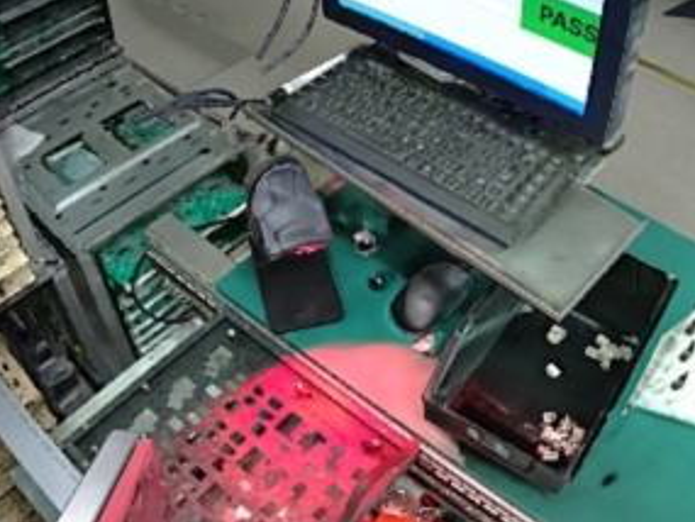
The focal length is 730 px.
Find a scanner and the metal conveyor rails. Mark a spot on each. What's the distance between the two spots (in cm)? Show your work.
Scanner: pixel (293, 296), depth ≈ 77.5 cm
Metal conveyor rails: pixel (179, 245), depth ≈ 83.7 cm
Gap across the image ≈ 16.2 cm
Depth gap = 83.7 − 77.5 = 6.2 cm
Straight-line distance = √(gap across the image² + depth gap²) = √(16.2² + 6.2²) = 17.3 cm
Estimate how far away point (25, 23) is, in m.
1.046
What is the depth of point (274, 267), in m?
0.802
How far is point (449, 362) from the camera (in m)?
0.643
